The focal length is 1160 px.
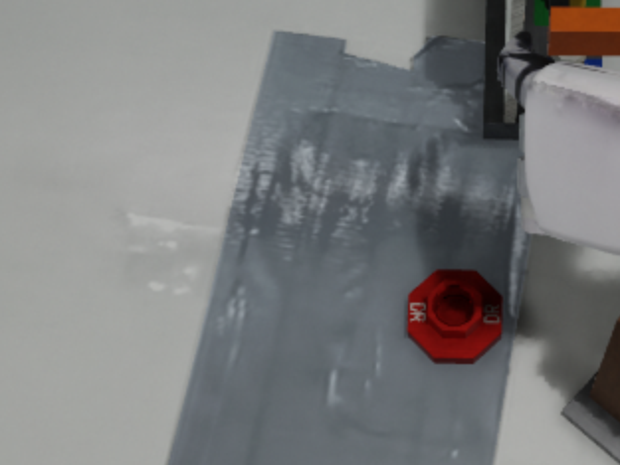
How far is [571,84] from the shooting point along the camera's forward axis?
483mm

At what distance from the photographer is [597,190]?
486mm

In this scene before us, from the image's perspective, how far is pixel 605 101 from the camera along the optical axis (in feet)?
1.546

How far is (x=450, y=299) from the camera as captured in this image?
694mm

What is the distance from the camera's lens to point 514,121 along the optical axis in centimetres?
71.6

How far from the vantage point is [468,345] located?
0.674 meters

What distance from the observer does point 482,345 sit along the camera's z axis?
2.207ft
